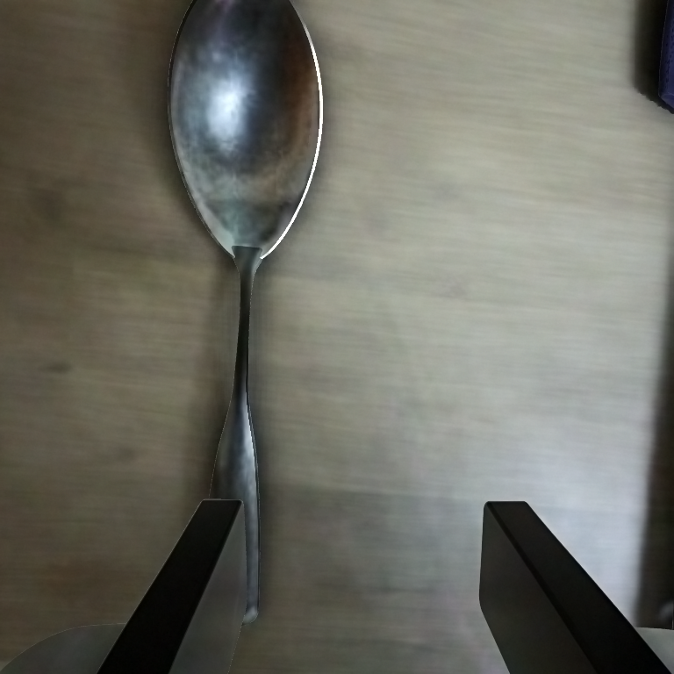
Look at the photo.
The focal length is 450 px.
**Camera distance of the spoon near (234,179)?
A. 12.9 cm
B. 8.0 cm**
A. 12.9 cm

**Camera distance of the surface at (133,389)?
A. 13.7 cm
B. 28.9 cm
C. 6.5 cm
D. 60.7 cm**
A. 13.7 cm

**Camera distance of the surface at (599,354)?
A. 4.5 cm
B. 8.2 cm
C. 15.0 cm**
C. 15.0 cm

**Camera distance of the surface at (409,100)?
A. 13.3 cm
B. 3.5 cm
C. 6.8 cm
D. 26.1 cm**
A. 13.3 cm

**Camera distance of the surface at (118,446)?
A. 20.9 cm
B. 13.9 cm**
B. 13.9 cm

